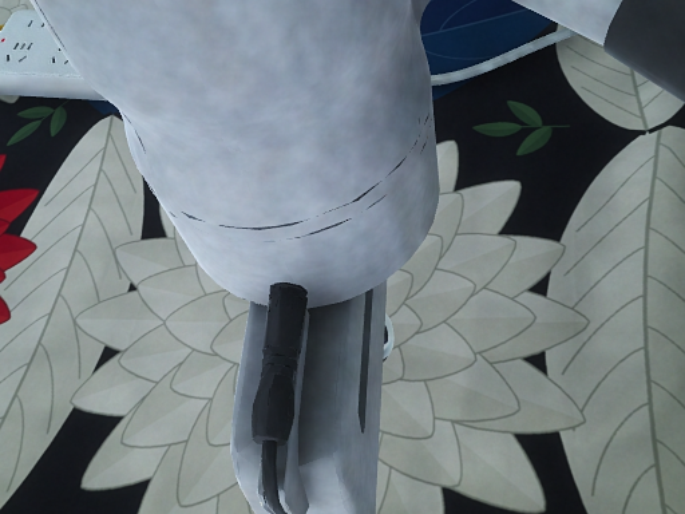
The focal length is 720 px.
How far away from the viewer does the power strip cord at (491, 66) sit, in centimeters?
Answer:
Approx. 50.1 centimetres.
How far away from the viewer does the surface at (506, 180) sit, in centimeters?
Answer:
Approx. 45.8 centimetres.
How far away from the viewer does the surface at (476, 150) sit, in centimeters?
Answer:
Approx. 47.4 centimetres.
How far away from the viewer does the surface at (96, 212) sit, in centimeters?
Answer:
Approx. 50.2 centimetres.
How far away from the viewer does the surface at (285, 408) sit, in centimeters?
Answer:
Approx. 19.1 centimetres.
